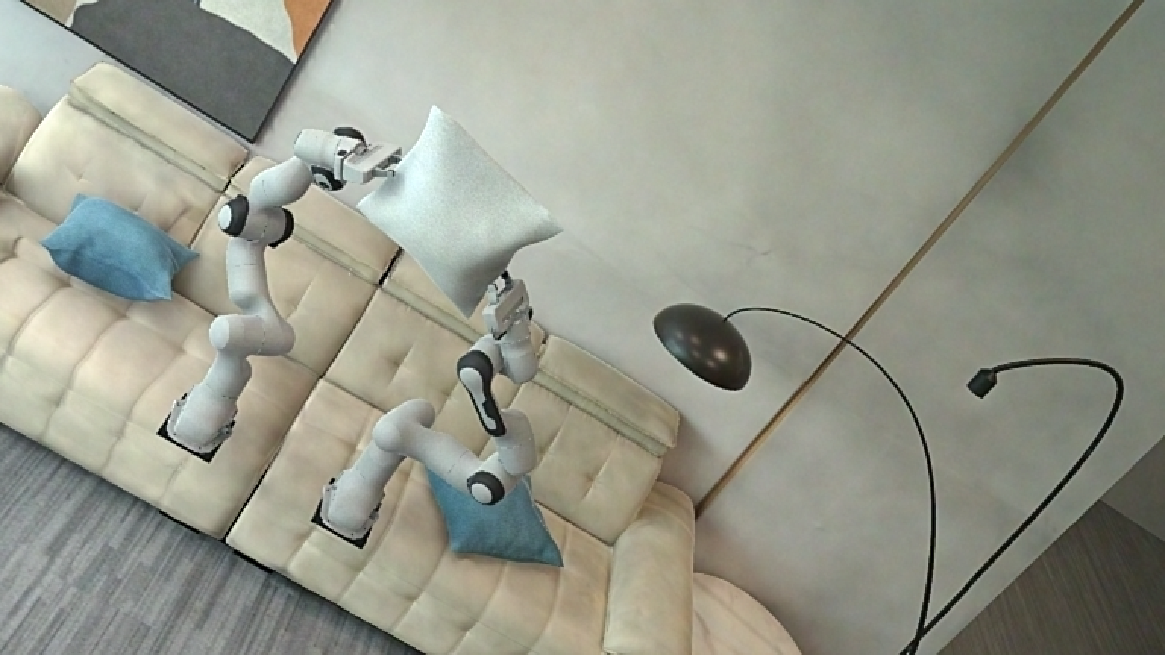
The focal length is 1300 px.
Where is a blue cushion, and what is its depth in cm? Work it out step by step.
Pixel: (90, 241)
Edge pixels: (64, 222), (171, 284)
Apparent span = sqrt((171 - 64)^2 + (284 - 222)^2) = 124 px
Actual span ≈ 37.6 cm
Depth = focal length * actual span / apparent span = 1300 * 37.6 / 124 = 394.2 cm
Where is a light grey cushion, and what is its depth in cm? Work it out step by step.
Pixel: (472, 209)
Edge pixels: (403, 159), (508, 265)
Apparent span = sqrt((508 - 403)^2 + (265 - 159)^2) = 149 px
Actual span ≈ 37.2 cm
Depth = focal length * actual span / apparent span = 1300 * 37.2 / 149 = 324.6 cm
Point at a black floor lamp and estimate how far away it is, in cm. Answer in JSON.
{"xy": [695, 351], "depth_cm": 419.3}
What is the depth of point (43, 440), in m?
3.896
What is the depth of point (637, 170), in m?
4.444
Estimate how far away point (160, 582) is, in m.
3.825
